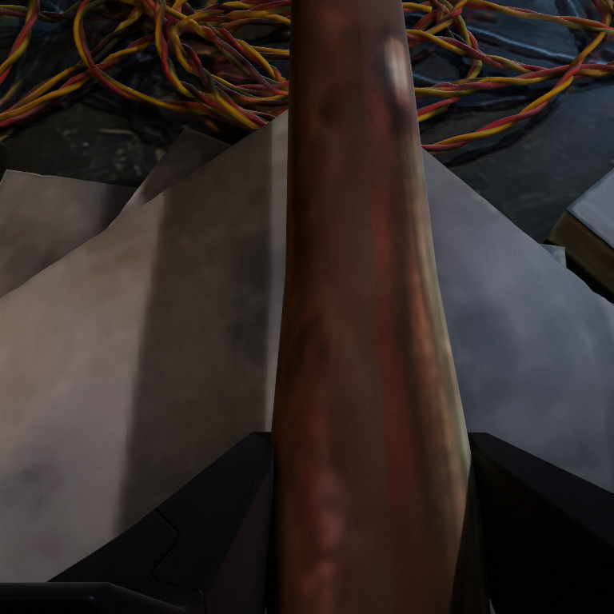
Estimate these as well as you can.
Tell me by how much the tangled extension cord at (x=258, y=10) is farther from the camera than pixel (x=524, y=308). I need it in mm. Leave out the unit. 120
Please determine whether pixel (x=121, y=57) is closer to the camera than pixel (x=257, y=554). True or false? false
pixel (x=281, y=281) further than 80 mm from cam
True or false? true
How much distance separates the camera from pixel (x=523, y=310) in mm? Leave out the unit. 172
how far pixel (x=281, y=281) from the tangled extension cord at (x=258, y=10)
I need it in mm. Leave out the unit. 173
